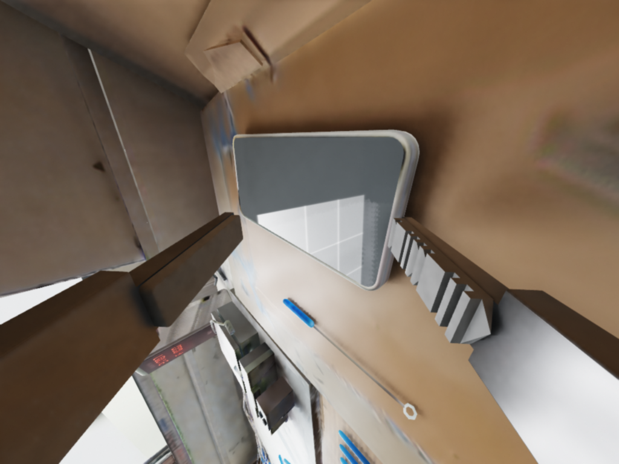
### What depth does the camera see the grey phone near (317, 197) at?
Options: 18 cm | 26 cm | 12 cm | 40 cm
12 cm

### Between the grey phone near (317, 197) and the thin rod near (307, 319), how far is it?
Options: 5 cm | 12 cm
12 cm

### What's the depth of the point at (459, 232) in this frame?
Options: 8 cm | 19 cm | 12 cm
8 cm

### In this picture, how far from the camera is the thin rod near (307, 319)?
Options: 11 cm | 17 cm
17 cm

